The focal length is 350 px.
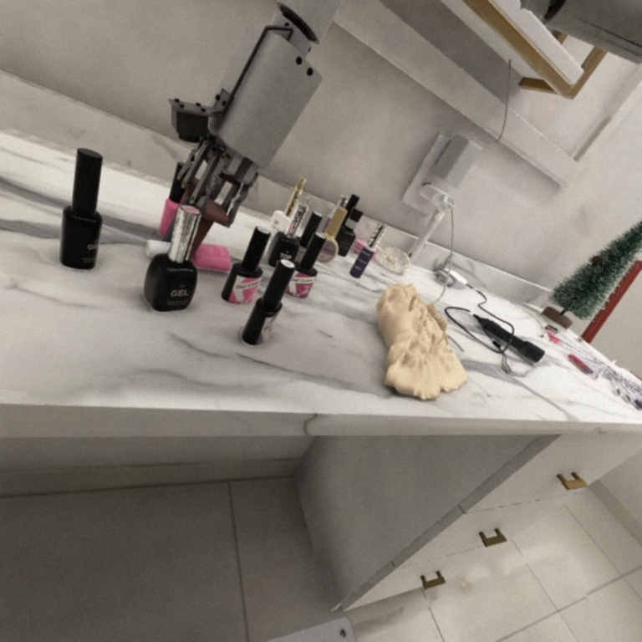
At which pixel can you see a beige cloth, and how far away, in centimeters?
(427, 363), 36.6 centimeters

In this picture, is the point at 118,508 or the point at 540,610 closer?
the point at 118,508

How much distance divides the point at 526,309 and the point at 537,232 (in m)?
0.201

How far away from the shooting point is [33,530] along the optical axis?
0.797 meters

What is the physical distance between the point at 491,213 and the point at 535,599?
138.5 cm

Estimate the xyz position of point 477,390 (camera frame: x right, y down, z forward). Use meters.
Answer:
(0.189, 0.084, 0.417)

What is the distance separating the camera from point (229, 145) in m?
0.266

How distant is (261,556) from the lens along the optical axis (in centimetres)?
96.4

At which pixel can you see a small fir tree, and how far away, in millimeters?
[609,263], 825 millimeters

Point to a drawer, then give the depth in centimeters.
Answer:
(506, 524), 84.2 centimeters

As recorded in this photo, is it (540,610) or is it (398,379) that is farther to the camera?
(540,610)

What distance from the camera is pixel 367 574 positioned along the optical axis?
0.836m

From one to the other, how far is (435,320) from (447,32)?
1.479 ft

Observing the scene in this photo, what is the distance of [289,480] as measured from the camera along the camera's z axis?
1190mm

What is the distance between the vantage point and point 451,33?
0.527m

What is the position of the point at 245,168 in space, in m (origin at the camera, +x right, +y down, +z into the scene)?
(-0.063, -0.127, 0.288)

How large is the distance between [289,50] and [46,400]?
267 millimetres

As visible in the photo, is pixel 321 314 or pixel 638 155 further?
pixel 638 155

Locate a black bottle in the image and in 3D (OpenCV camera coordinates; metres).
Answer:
[257,324], at (-0.052, 0.003, 0.284)

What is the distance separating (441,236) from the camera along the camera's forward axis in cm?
76.9

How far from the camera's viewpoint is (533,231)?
85.2cm
